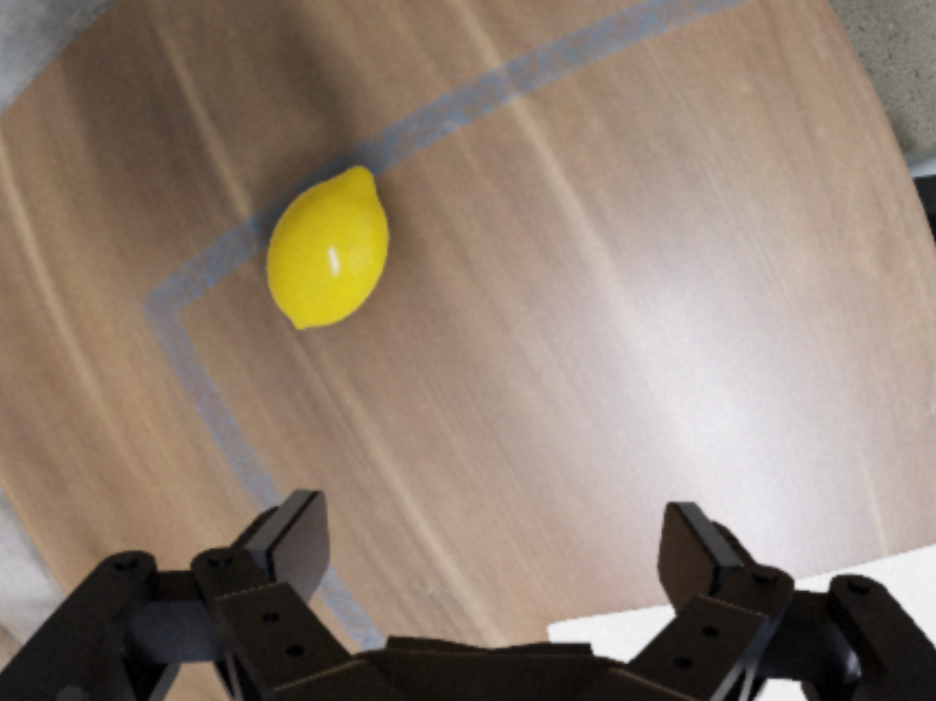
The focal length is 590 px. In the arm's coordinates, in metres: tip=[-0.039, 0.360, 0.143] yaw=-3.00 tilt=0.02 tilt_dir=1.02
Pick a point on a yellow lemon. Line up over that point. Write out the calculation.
Yellow lemon: pixel (319, 270)
Spot straight below the gripper: (505, 375)
Gap right in the picture ≈ -0.092 m
Gap up in the picture ≈ 0.060 m
Picture right, in the arm's axes = (cos(yaw), sin(yaw)) = (cos(-3.00), sin(-3.00)) = (-0.990, -0.141)
Picture up, in the arm's axes = (-sin(yaw), cos(yaw)) = (0.141, -0.990)
Move = gap right × picture right + gap up × picture up = -0.092 × (-0.990, -0.141) + 0.060 × (0.141, -0.990) = (0.100, -0.046) m
Target = tip + move = (-0.039, 0.360) + (0.100, -0.046) = (0.061, 0.314) m
Length of the move = √(0.100² + (-0.046)²) = 0.110 m
Lined up before moving (within 0.02 m)? 0.110 ≥ 0.02, so no
